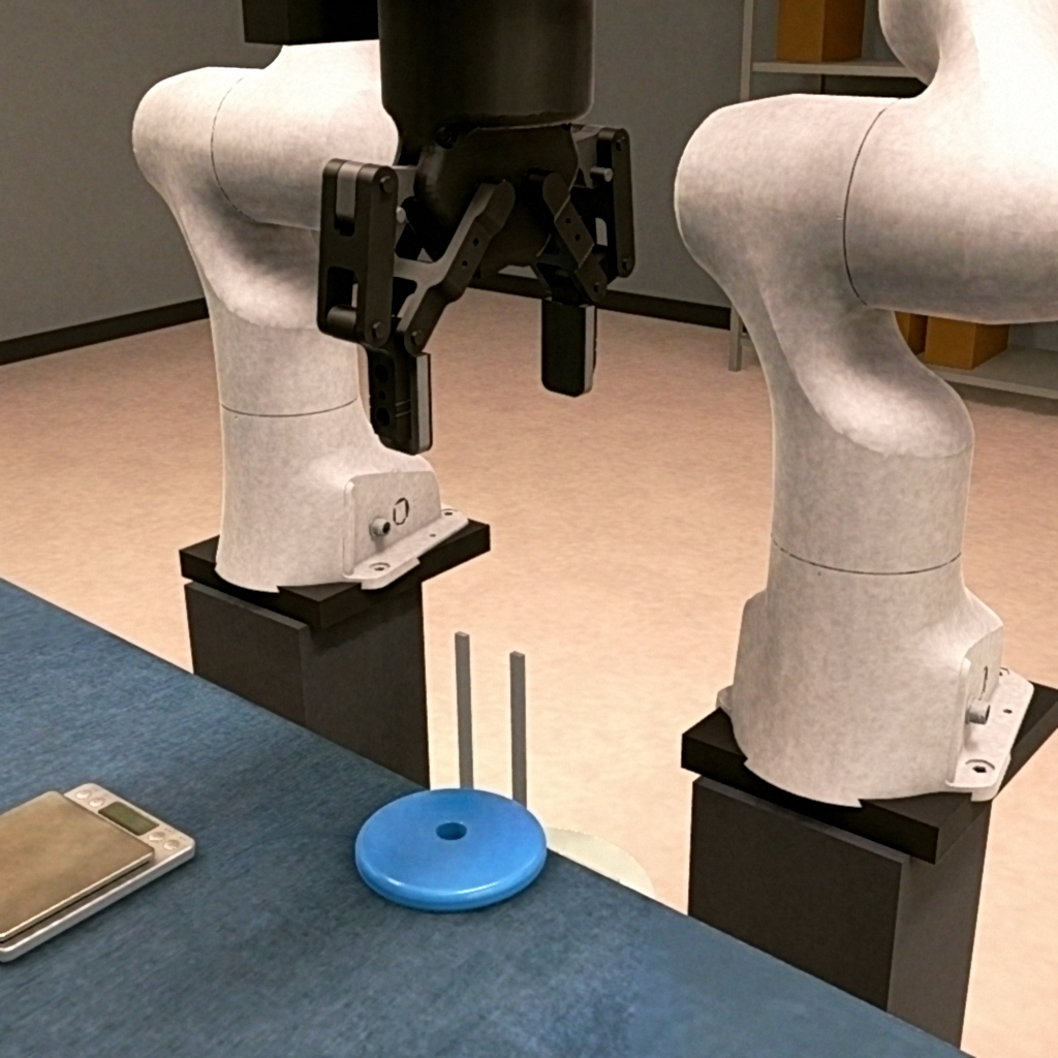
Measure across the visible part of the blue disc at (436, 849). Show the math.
Actual size ≈ 10.7 cm
Endpoints: (355, 849), (546, 849)
Apparent size = 546 − 355 = 191 px
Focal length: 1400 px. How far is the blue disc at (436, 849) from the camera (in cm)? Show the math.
Distance from the camera = focal length × actual size ÷ apparent size = 1400 × 10.7 ÷ 191 = 78.4 cm
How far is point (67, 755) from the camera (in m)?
0.907
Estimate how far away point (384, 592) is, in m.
1.131
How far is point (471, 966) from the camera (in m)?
0.709
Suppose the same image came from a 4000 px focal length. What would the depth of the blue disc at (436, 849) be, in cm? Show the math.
Distance from the camera = focal length × actual size ÷ apparent size = 4000 × 10.7 ÷ 191 = 224.1 cm
